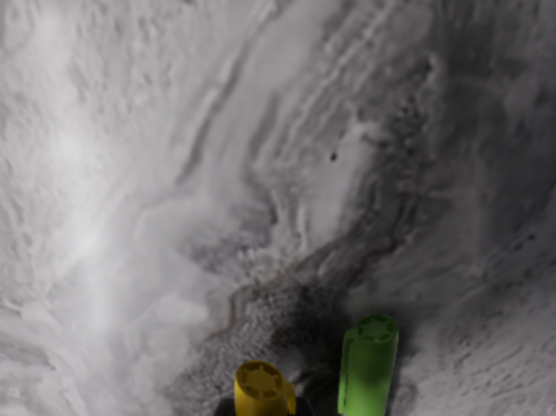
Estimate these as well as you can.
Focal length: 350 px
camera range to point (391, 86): 7.9 cm
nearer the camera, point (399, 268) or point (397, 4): point (397, 4)
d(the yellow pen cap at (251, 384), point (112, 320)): 5.2 cm
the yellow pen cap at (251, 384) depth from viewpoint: 7.8 cm
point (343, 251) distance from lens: 9.5 cm
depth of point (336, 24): 7.4 cm
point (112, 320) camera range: 10.4 cm
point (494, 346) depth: 10.7 cm
